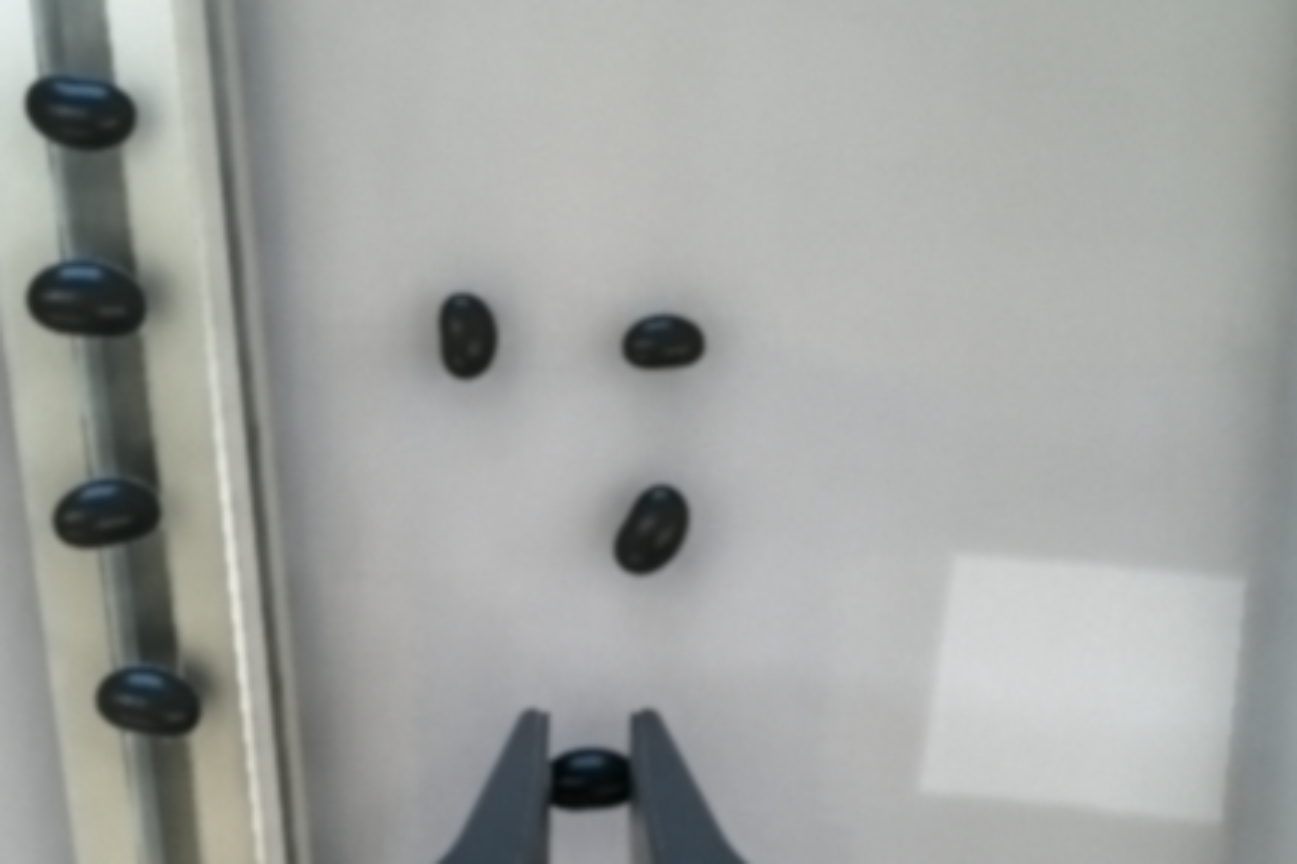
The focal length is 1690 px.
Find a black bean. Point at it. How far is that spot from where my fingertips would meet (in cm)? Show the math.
Where the fingertips would meet: pixel (595, 763), depth ≈ 16.7 cm
Black bean: pixel (64, 303), depth ≈ 14.6 cm
Forward = object depth - fingertip depth = 14.6 - 16.7 = -2.1 cm
Right of the fingertips ≈ -4.6 cm
Down from the fingertips ≈ -4.2 cm
Straight-line distance = sqrt(forward^2 + right^2 + down^2) = sqrt((-2.1)^2 + (-4.6)^2 + (-4.2)^2) = 6.6 cm
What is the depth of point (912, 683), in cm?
18.4
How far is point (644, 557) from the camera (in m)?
0.17
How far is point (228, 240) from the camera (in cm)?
16.3
